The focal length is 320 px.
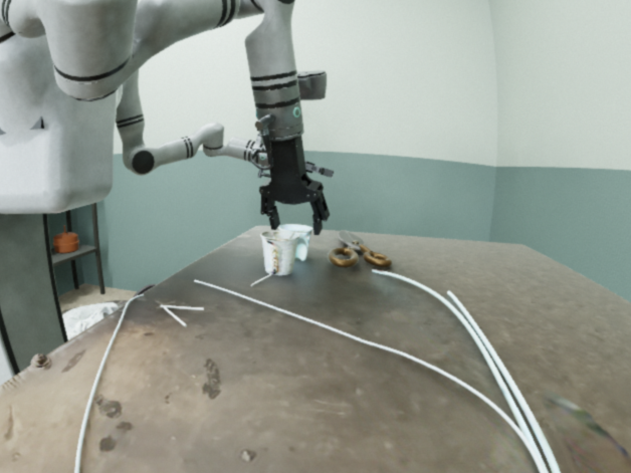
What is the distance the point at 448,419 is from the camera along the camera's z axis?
0.532 feet

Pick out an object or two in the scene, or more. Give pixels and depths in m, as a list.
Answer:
- large scissors (368, 257): 0.472 m
- long white tube (495, 372): 0.198 m
- long thin white strand (495, 408): 0.154 m
- white cup (278, 262): 0.404 m

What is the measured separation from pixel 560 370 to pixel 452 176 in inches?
72.52

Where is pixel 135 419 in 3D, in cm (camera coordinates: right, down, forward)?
(-10.0, 10.5, 14.1)

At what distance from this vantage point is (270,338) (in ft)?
0.831

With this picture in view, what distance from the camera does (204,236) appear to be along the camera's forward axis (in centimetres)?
211.2

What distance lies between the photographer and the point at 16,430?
0.322ft

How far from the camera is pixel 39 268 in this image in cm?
46.7

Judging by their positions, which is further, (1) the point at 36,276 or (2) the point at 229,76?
(2) the point at 229,76

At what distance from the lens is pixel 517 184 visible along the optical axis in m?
1.520

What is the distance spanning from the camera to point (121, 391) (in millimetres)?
161

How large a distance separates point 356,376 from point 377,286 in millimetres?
189

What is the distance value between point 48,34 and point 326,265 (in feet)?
1.397

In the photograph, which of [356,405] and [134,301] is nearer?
[356,405]

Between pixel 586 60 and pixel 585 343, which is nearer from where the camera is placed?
pixel 585 343

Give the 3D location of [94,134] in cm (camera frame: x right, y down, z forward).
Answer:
(-34.0, -16.0, 39.8)

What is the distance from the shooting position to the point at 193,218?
2.095 meters

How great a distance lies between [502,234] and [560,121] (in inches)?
31.25
